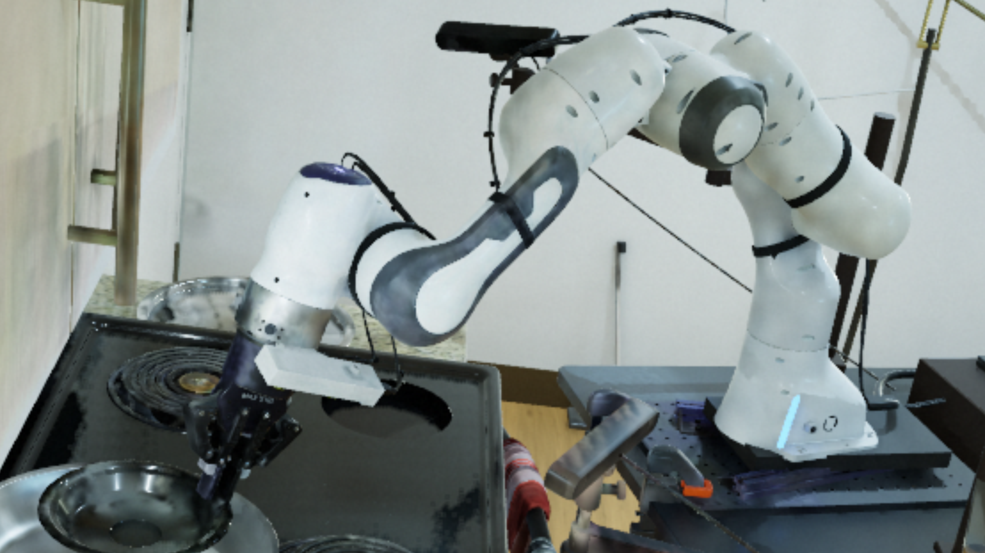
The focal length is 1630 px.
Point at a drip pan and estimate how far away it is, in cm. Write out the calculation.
Position in the image: (176, 528)
Edge pixels: (37, 512), (232, 512)
Size in the image = 232 − 37 = 195 px
Actual size ≈ 18.6 cm
Depth = focal length × actual size ÷ size in the image = 1630 × 18.6 ÷ 195 = 155.5 cm
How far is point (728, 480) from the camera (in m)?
2.118
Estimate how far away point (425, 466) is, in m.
1.992
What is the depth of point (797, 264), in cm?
208.2
